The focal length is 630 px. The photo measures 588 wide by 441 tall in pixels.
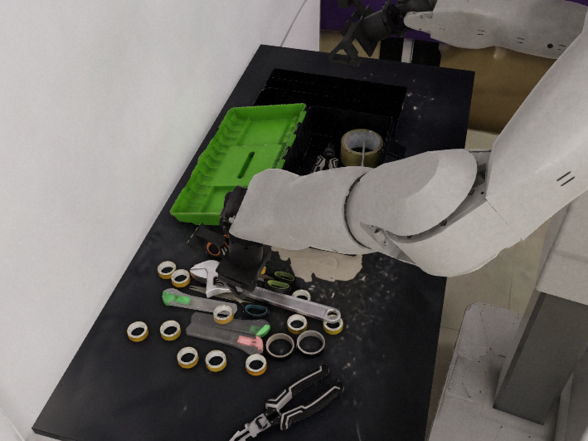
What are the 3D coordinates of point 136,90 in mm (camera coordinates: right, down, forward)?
(-287, -235, 1154)

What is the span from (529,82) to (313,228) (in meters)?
2.029

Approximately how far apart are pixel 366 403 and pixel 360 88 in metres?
0.862

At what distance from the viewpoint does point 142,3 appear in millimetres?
1118

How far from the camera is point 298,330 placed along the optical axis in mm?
1113

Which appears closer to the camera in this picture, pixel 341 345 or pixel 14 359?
pixel 14 359

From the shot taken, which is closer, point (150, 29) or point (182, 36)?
point (150, 29)

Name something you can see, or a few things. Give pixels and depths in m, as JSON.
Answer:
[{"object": "silver adjustable wrench", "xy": [317, 309], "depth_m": 1.132}, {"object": "cutter knife", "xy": [201, 332], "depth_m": 1.117}, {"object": "ring", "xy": [279, 336], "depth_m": 1.109}, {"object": "blue handled scissors", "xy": [246, 305], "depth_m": 1.157}]

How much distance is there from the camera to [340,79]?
162.9cm

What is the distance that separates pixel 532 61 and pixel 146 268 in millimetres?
1832

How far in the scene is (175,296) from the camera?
3.841 feet

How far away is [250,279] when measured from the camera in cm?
105.6

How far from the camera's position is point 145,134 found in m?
1.221

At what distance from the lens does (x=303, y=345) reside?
43.43 inches

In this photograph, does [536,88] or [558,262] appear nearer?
[536,88]

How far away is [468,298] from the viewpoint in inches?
81.85

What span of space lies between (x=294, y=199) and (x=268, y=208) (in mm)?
71

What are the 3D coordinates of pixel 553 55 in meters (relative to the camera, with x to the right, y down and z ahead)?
(0.490, -0.311, 1.194)
